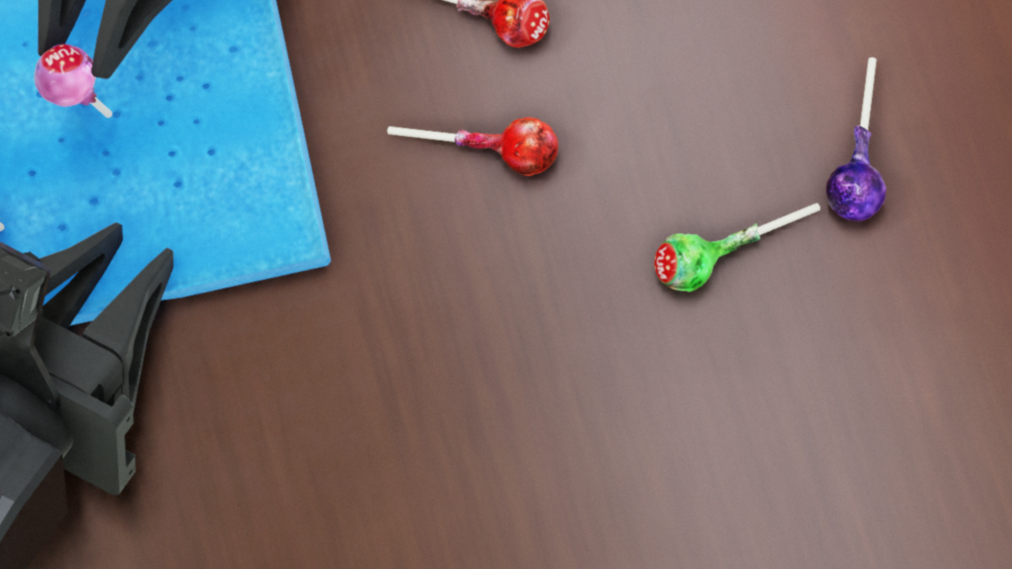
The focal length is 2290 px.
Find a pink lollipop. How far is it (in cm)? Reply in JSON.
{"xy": [70, 65], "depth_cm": 97.3}
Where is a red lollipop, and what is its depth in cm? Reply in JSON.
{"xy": [529, 157], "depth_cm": 102.9}
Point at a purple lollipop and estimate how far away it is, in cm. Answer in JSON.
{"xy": [861, 193], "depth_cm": 100.4}
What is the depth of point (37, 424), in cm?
95.8
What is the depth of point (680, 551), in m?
1.006
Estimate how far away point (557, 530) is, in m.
1.014
